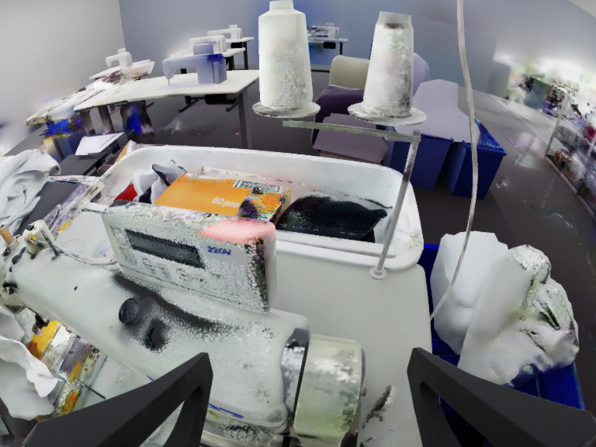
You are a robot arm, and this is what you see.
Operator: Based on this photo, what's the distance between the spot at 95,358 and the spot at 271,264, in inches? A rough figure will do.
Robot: 16
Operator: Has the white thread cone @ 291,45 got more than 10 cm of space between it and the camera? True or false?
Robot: True
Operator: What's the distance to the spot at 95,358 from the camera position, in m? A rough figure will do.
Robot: 0.34
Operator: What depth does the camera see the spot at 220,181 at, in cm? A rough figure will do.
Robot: 74
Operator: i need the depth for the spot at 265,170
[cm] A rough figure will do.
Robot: 83
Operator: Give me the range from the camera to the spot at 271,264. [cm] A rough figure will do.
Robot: 19
